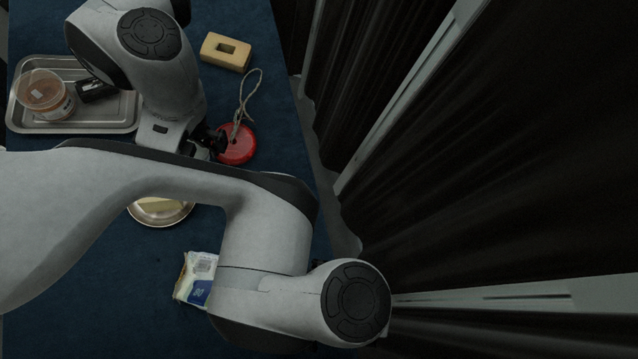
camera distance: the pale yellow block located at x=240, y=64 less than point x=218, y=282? no
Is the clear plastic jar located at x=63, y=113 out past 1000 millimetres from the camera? no
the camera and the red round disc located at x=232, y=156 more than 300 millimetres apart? yes
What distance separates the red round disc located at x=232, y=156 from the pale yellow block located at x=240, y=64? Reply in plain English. The pale yellow block located at x=240, y=64 lies at a distance from the red round disc located at x=232, y=156 of about 224 millimetres.
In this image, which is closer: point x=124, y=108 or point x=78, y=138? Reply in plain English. Depth-wise, of point x=124, y=108 and point x=78, y=138, the nearer is point x=78, y=138.
